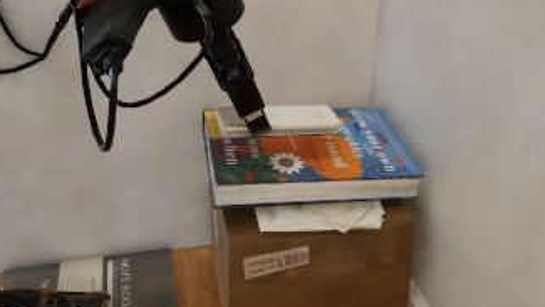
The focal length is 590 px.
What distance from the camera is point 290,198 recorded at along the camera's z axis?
25.35 inches

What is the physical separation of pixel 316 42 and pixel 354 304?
1.081 ft

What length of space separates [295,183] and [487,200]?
0.196m

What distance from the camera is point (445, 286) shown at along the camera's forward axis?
25.64 inches

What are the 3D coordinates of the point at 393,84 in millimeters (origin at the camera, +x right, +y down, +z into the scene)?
(154, -88, 739)

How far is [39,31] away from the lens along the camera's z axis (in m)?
0.683

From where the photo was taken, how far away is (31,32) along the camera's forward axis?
0.682m

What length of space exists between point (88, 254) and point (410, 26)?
0.527 m

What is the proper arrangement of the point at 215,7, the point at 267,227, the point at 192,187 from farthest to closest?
the point at 192,187, the point at 267,227, the point at 215,7

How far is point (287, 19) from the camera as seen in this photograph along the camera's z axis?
2.432ft

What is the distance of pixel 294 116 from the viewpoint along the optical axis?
2.098 ft

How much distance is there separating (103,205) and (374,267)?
37.3 cm

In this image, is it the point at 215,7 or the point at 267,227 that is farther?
the point at 267,227

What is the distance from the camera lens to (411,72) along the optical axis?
684mm

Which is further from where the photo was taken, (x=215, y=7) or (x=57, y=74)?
(x=57, y=74)

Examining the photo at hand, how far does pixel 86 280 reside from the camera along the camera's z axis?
2.627ft

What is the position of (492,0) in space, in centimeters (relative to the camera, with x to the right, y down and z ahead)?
(19.7, -13.6, 50.8)
